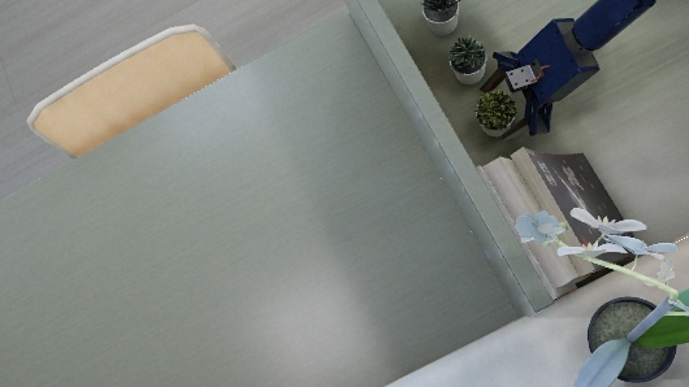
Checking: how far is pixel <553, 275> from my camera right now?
72.6 cm.
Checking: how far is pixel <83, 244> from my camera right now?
114.5 cm.
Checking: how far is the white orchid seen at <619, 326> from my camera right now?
66.1 cm.
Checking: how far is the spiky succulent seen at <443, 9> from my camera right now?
101.2 cm.
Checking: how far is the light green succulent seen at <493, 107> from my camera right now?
93.8 cm.
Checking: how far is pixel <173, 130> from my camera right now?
115.2 cm.
